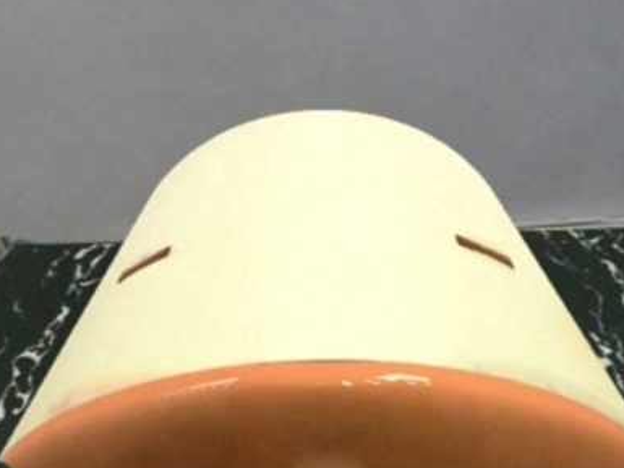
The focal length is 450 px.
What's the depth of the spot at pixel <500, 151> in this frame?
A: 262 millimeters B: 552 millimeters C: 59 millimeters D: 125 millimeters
B: 552 millimeters
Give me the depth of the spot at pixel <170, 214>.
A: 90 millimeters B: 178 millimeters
B: 178 millimeters
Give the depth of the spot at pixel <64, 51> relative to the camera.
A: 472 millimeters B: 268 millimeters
A: 472 millimeters
